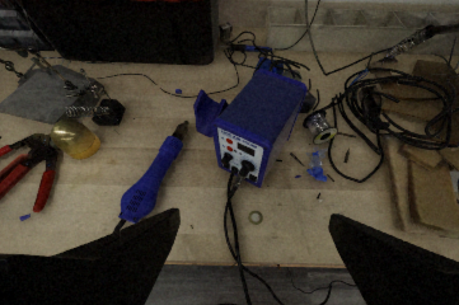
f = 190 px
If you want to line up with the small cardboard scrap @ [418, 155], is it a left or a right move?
Right
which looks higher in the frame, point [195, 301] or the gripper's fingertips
The gripper's fingertips
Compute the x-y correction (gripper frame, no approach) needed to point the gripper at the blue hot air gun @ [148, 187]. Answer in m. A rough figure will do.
Left 0.18 m; down 0.06 m
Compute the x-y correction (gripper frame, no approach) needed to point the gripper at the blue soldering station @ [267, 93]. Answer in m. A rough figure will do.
Right 0.03 m; up 0.09 m
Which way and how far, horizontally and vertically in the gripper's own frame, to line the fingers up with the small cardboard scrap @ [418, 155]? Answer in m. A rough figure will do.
Right 0.35 m; down 0.02 m
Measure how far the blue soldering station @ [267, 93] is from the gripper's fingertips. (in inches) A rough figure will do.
10 in
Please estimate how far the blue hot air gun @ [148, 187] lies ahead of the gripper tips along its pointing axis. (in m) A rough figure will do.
0.21 m
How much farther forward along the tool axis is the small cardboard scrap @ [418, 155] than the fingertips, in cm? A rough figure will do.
28 cm
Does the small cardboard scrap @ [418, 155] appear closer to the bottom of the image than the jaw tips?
No
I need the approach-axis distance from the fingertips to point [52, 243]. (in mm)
170 mm
